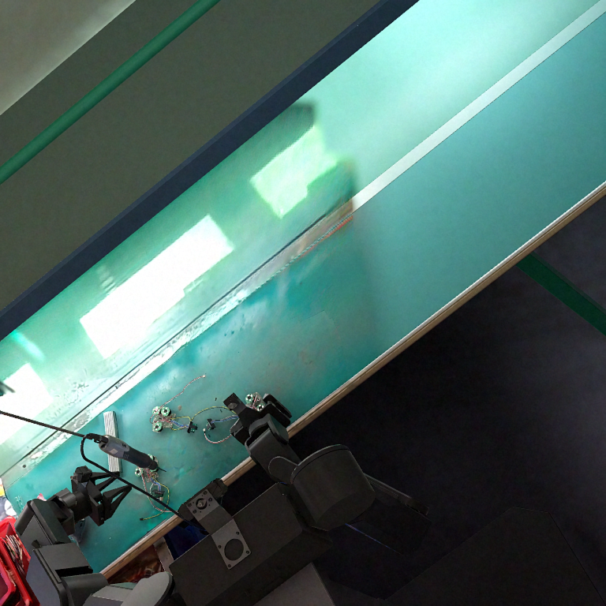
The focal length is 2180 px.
The surface at column 370, row 523 and the circuit board @ column 162, row 417 are 2.7 feet apart.
The surface at column 144, row 48 and the surface at column 82, row 578 are 4.0 feet apart.
The surface at column 480, row 535 and the surface at column 112, row 596 are 3.3 feet apart.
The surface at column 305, row 555 and the surface at column 10, row 536 are 3.5 feet apart.
The range from the camera to the circuit board @ column 162, row 417 is 15.3 feet.
The surface at column 305, row 555 lies at roughly 12.8 feet from the camera.
The depth of the surface at column 370, row 523 is 13.0 feet.
